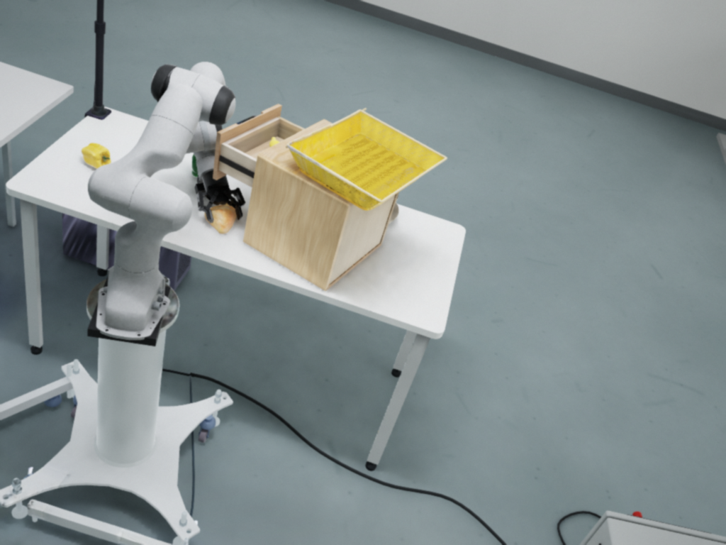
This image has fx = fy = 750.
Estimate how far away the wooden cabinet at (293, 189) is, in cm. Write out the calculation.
True size ≈ 57.2 cm
Edge pixels: (231, 125), (362, 260)
Size in the image = √((362 - 231)² + (260 - 125)²) = 188 px
Depth = focal length × true size / size in the image = 750 × 57.2 / 188 = 228.2 cm
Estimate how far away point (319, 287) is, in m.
2.254
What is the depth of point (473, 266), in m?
3.809
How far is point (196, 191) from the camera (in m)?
2.420
